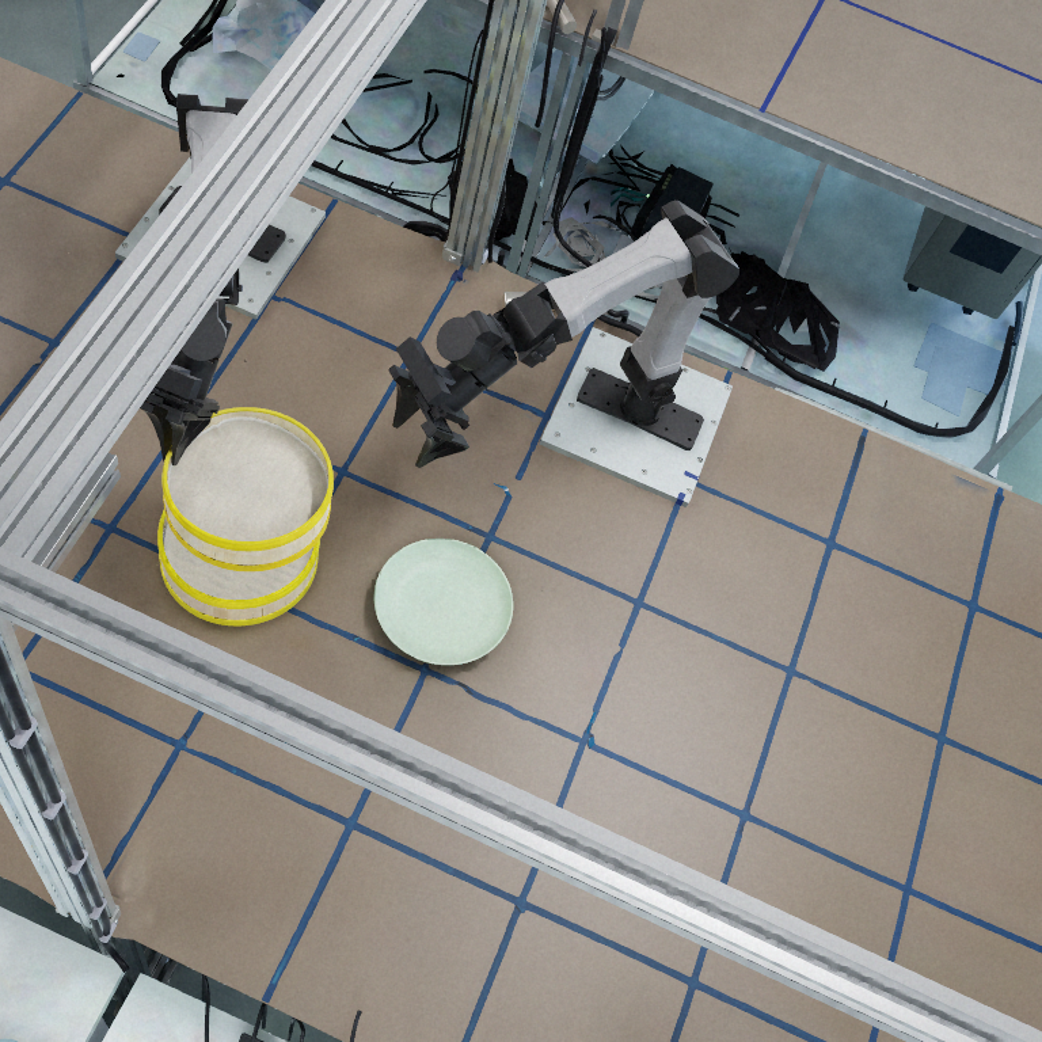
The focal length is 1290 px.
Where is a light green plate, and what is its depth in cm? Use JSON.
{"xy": [417, 603], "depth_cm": 184.3}
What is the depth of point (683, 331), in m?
1.840
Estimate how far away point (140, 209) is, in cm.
211.8
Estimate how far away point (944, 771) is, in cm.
185.4
